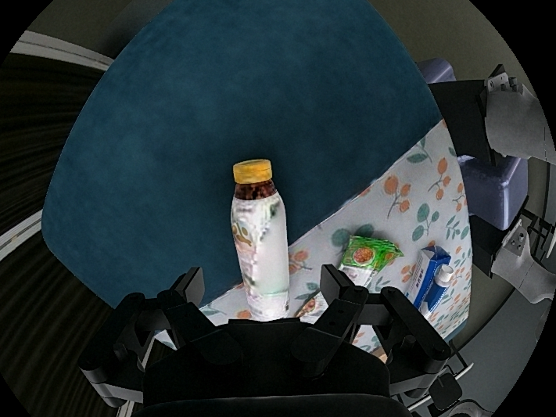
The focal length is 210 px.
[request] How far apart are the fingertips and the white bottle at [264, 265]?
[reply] 75 mm
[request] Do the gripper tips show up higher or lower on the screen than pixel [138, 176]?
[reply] lower
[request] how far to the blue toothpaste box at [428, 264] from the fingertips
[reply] 323 mm
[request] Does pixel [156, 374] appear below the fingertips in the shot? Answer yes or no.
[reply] yes
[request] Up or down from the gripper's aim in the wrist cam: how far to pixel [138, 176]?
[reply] up by 80 mm
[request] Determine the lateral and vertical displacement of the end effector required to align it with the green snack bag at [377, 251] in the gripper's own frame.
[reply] right by 175 mm, down by 29 mm
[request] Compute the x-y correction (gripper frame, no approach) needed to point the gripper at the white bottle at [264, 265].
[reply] right by 4 mm, down by 22 mm
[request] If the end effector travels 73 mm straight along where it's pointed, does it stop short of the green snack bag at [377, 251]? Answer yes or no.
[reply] yes
